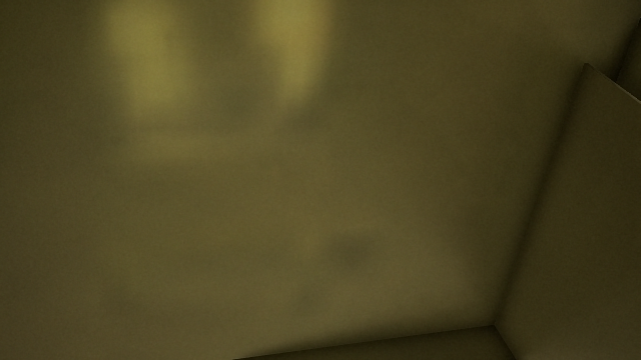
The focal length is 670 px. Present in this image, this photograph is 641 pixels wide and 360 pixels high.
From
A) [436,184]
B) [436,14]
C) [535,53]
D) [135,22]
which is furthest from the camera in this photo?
[436,184]

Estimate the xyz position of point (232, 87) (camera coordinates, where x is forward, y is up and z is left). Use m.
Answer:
(0.251, 0.035, 0.033)

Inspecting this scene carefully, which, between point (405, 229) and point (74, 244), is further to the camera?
point (405, 229)

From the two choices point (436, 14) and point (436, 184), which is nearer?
point (436, 14)

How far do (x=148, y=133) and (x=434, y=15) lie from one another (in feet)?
0.39

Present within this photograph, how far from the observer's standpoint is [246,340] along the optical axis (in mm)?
331

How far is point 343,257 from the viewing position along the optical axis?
31.6cm

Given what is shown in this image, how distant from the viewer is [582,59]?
0.29 metres

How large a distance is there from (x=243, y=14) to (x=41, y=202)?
10.7 cm

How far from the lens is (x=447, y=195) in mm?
310

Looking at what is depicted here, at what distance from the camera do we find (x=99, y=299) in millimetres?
292

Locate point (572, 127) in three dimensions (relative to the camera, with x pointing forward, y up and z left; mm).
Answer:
(298, 23, -112)

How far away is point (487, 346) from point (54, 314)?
220 mm

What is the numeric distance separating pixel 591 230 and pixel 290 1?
16.2cm

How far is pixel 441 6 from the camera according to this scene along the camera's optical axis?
255 millimetres

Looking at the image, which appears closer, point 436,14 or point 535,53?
point 436,14

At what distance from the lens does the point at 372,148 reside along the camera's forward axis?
0.28 metres

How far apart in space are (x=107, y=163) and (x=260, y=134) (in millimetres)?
60

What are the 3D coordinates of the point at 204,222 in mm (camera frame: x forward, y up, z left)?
(283, -18, 49)

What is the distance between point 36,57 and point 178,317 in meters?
0.14

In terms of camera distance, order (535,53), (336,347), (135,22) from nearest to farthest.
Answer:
1. (135,22)
2. (535,53)
3. (336,347)

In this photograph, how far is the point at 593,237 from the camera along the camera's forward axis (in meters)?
0.29

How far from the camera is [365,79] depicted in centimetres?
26.4
